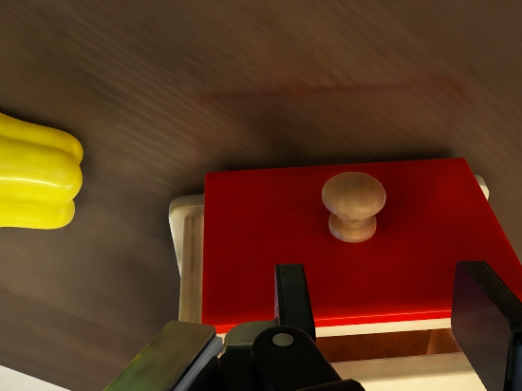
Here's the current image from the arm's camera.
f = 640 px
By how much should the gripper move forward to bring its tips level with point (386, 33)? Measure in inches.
4.0 inches ahead.
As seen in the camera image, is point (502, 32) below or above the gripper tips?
Point (502, 32) appears above the gripper tips in the camera image.
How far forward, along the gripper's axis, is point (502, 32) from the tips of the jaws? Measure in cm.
Around 10.2 centimetres to go.
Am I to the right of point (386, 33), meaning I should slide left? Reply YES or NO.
NO
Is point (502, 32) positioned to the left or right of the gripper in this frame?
right
